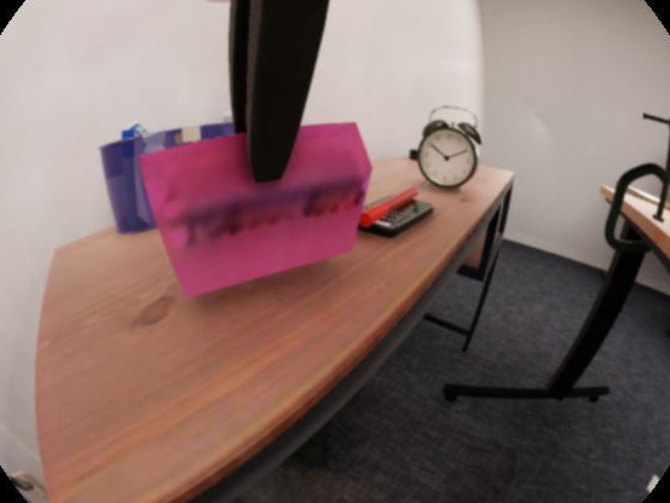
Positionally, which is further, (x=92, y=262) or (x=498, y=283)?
(x=498, y=283)

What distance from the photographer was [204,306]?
14.6 centimetres

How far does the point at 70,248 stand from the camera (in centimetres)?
22.3

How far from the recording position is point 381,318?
139 mm

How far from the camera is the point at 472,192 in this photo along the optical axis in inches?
15.71

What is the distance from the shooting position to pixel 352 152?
0.463 ft

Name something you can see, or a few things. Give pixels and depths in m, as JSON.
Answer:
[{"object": "handheld electronic gadget", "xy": [394, 218], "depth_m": 0.243}]

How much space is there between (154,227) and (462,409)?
3.289ft

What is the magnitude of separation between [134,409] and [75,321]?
10.0 cm

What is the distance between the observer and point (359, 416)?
0.788m

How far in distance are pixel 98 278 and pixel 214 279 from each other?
14.0 cm

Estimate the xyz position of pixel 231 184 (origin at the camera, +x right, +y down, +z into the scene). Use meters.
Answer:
(-0.047, -0.030, 0.115)

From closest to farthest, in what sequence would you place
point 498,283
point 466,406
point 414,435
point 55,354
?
1. point 55,354
2. point 414,435
3. point 466,406
4. point 498,283

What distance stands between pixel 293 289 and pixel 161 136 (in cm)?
23.4

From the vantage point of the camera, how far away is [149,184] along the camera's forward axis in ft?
0.311

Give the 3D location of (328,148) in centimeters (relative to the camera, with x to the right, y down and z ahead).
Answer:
(-0.3, -5.3, 13.3)

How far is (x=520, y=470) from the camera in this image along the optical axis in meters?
0.509

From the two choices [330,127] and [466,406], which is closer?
[330,127]
